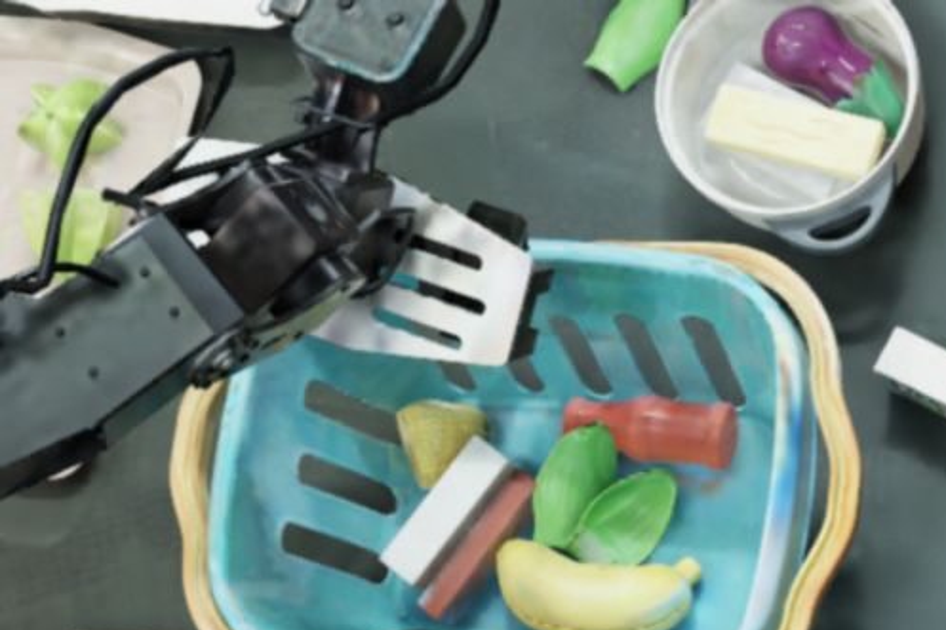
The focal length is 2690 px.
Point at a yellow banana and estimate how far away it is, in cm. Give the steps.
Pixel: (568, 596)
Edges: (500, 584), (690, 605)
Size in the image = √((690 − 500)² + (605 − 584)²) = 191 px
True size ≈ 8.4 cm
Depth = focal length × true size ÷ size in the image = 2690 × 8.4 ÷ 191 = 118.3 cm
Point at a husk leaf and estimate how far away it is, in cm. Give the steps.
Pixel: (604, 533)
Edges: (596, 497), (660, 540)
Size in the image = √((660 − 596)² + (540 − 497)²) = 77 px
True size ≈ 3.5 cm
Depth = focal length × true size ÷ size in the image = 2690 × 3.5 ÷ 77 = 122.3 cm
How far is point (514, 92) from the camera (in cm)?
126.6
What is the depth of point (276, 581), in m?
1.137
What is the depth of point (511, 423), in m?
1.221
